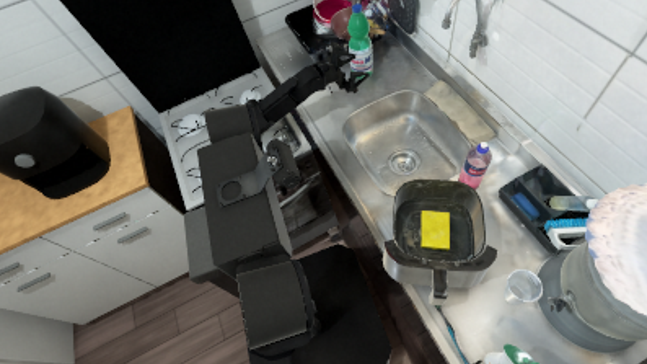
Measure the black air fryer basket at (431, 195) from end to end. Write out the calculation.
True size: about 33.5 cm
Edge pixels: (440, 179), (440, 304)
Apparent size = 304 - 179 = 125 px
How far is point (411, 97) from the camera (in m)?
1.331
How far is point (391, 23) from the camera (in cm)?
146.4
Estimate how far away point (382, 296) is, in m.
1.823
